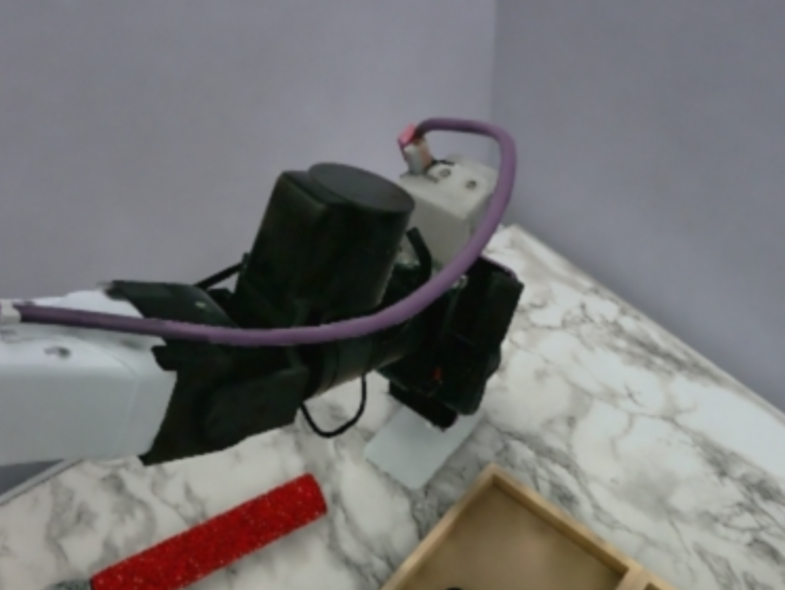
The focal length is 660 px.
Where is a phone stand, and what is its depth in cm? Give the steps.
Position in the image: (419, 447)
Endpoints: (397, 411), (450, 456)
Apparent size = √((450 - 397)² + (456 - 411)²) = 70 px
Real size ≈ 6.8 cm
Distance from the camera = focal length × real size / apparent size = 660 × 6.8 / 70 = 64.1 cm
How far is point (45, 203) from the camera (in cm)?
50.8
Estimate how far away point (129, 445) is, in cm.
27.9
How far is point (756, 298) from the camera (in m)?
0.60
